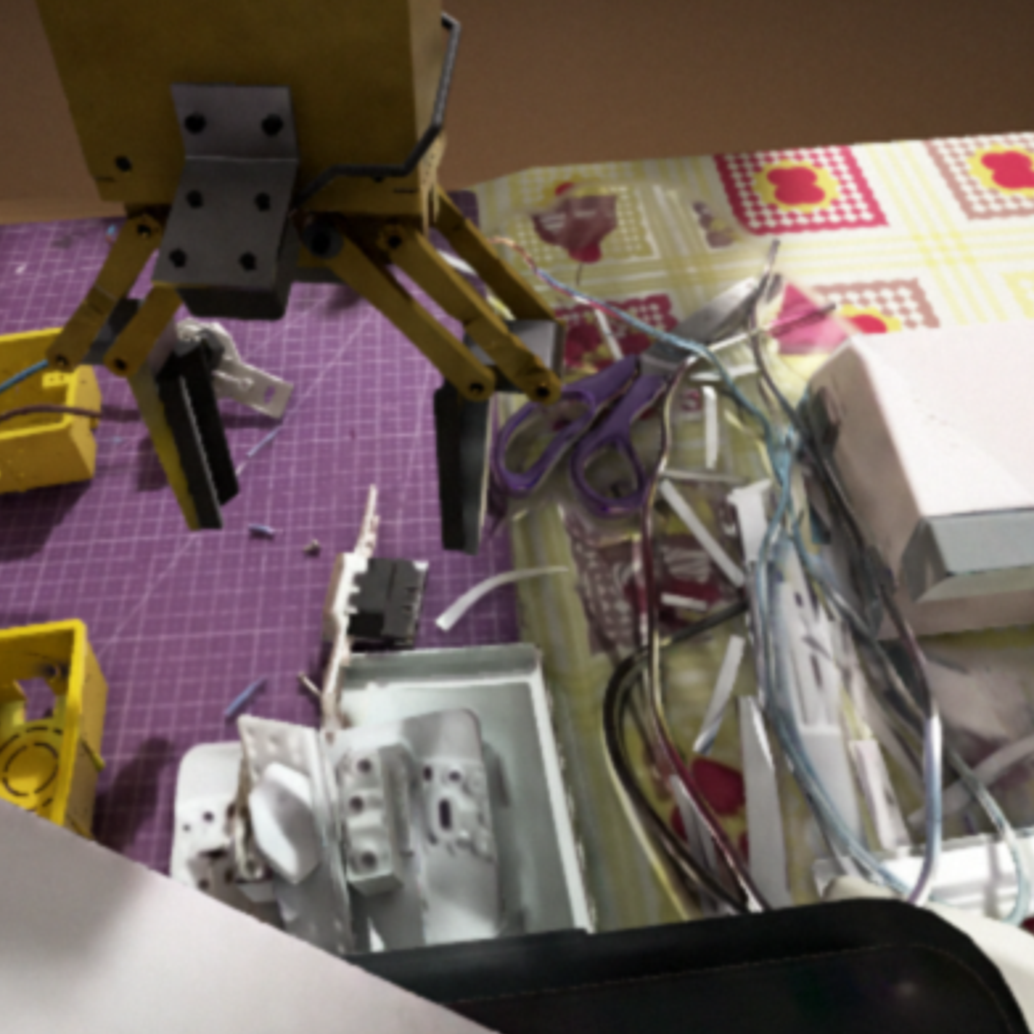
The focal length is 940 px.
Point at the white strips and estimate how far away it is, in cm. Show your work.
Location: (792, 654)
Endpoints: (777, 525), (829, 806)
Apparent span = √((829 - 777)² + (806 - 525)²) = 286 px
Actual span ≈ 11.4 cm
Distance = focal length · actual span / apparent span = 940 · 11.4 / 286 = 37.5 cm
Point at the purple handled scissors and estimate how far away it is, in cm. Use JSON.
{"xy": [622, 371], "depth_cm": 45.3}
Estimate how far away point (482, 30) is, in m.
2.135
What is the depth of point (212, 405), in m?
0.312
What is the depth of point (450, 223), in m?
0.261
